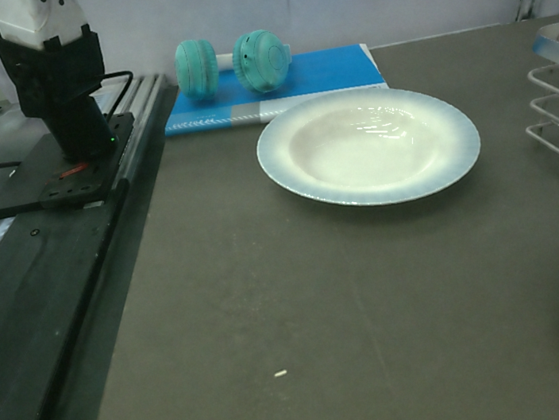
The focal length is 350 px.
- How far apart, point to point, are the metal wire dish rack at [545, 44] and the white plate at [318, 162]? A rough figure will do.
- 8 in.
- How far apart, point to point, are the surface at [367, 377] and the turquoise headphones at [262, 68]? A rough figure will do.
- 16 in.
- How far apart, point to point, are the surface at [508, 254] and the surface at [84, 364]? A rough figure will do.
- 13 in.
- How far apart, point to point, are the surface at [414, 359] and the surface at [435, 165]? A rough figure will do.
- 7 in.
